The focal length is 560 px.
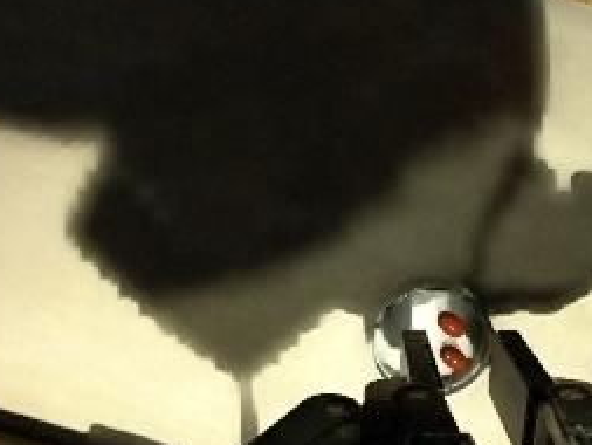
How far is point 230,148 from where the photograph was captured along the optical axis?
0.177m

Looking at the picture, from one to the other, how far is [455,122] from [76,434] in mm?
170

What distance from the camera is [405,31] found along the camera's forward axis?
6.53 inches

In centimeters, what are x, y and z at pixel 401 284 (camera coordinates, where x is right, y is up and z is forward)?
(3.4, -2.0, 17.9)

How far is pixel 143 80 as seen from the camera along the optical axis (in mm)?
176

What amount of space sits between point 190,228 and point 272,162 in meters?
0.034

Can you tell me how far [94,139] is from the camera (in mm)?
181

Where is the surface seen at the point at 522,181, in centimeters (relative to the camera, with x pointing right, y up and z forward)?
(7.0, 1.2, 17.0)

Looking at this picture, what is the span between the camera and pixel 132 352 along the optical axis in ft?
0.640

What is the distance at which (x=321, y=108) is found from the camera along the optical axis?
0.565 feet

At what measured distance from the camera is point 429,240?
0.177 metres

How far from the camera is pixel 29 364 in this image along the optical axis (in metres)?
0.200

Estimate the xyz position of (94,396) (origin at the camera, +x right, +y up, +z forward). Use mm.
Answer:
(-71, -63, 200)

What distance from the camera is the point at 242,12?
169 mm
